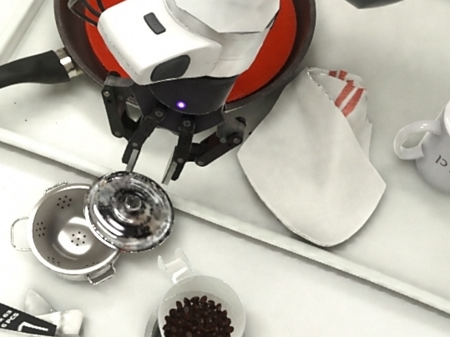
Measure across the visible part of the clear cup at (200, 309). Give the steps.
Physical span: about 8.2 cm
Endpoints: (158, 309), (244, 309)
Span in the image = 244 - 158 = 86 px
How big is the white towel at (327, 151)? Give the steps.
Physical span: about 17.3 cm
Endpoints: (278, 218), (366, 99)
Span in the image = sqrt((366 - 278)^2 + (218 - 99)^2) = 148 px
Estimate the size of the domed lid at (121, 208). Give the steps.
Physical span: about 9.6 cm
Endpoints: (87, 191), (170, 232)
Span in the image = sqrt((170 - 87)^2 + (232 - 191)^2) = 93 px
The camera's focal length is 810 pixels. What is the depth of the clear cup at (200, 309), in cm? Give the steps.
Distance from the camera = focal length * physical span / span in the image = 810 * 8.2 / 86 = 77.2 cm
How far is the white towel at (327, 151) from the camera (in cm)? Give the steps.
Distance from the camera = focal length * physical span / span in the image = 810 * 17.3 / 148 = 94.7 cm
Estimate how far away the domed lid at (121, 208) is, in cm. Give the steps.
Distance from the camera = focal length * physical span / span in the image = 810 * 9.6 / 93 = 83.6 cm
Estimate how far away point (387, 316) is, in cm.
85.8
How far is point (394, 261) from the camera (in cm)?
88.5
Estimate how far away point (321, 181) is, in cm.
88.6
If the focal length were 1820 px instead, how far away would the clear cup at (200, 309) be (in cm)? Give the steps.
Distance from the camera = focal length * physical span / span in the image = 1820 * 8.2 / 86 = 173.5 cm
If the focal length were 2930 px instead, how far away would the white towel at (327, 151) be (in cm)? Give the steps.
Distance from the camera = focal length * physical span / span in the image = 2930 * 17.3 / 148 = 342.5 cm
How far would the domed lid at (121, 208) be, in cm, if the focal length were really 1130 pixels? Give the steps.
Distance from the camera = focal length * physical span / span in the image = 1130 * 9.6 / 93 = 116.6 cm
